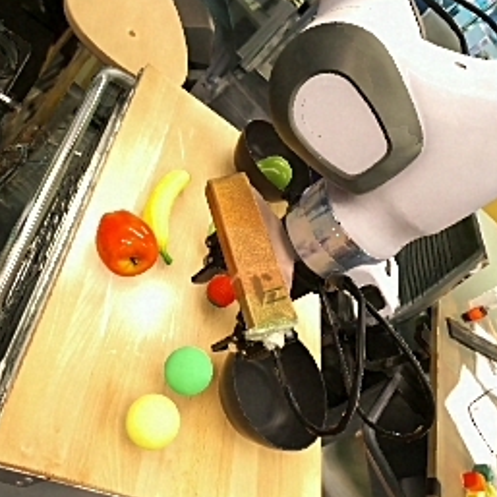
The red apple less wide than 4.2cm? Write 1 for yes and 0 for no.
0
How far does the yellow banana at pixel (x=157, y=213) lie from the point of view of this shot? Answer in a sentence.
I'd estimate 62.8cm.
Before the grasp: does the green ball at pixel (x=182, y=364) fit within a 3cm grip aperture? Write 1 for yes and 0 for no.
0
